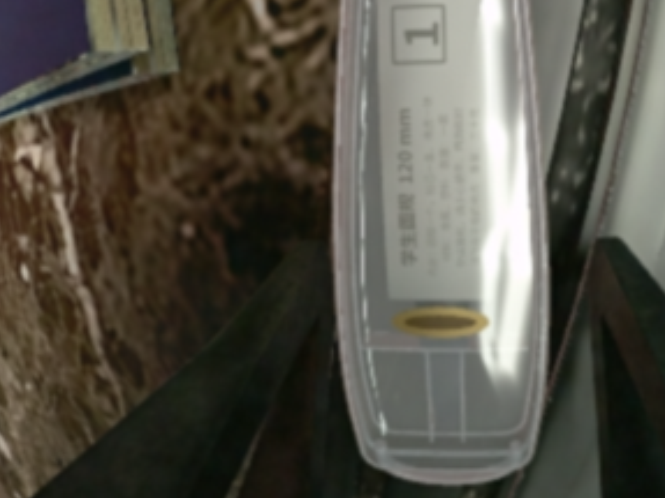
Prompt: Quick one: depth of the clear plastic case at pixel x=478, y=404?
Response: 0.105 metres

Prompt: Tell me the distance between pixel x=19, y=394 and the clear plastic case at pixel x=478, y=404.
Response: 0.168 metres

Prompt: Which one is closer up, pixel x=279, y=151 or pixel x=383, y=473?
Response: pixel x=279, y=151

